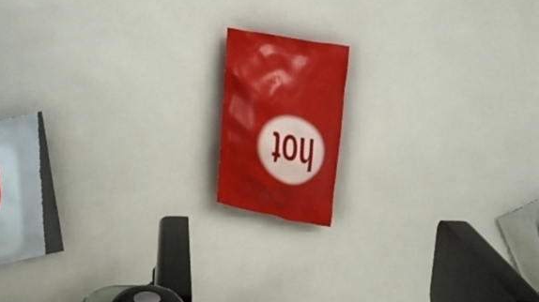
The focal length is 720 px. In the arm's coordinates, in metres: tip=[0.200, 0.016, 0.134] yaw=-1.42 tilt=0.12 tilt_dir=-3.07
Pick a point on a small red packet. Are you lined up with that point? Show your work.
Small red packet: at (308, 78)
Where the gripper would land: (275, 141)
Offset right in the image: about 0.010 m
Offset up in the image: about 0.019 m
Image right, in the arm's axes = (cos(yaw), sin(yaw)) = (cos(-1.42), sin(-1.42)) = (0.150, -0.989)
Image up, in the arm's axes = (-sin(yaw), cos(yaw)) = (0.989, 0.150)
Move = offset right * image right + offset up * image up = 0.010 * (0.150, -0.989) + 0.019 * (0.989, 0.150) = (0.020, -0.007) m
Goal = tip + move = (0.200, 0.016) + (0.020, -0.007) = (0.220, 0.009) m
Distance to move = sqrt(0.020^2 + (-0.007)^2) = 0.021 m
Lined up (within 0.02 m)? 0.021 >= 0.02, so no
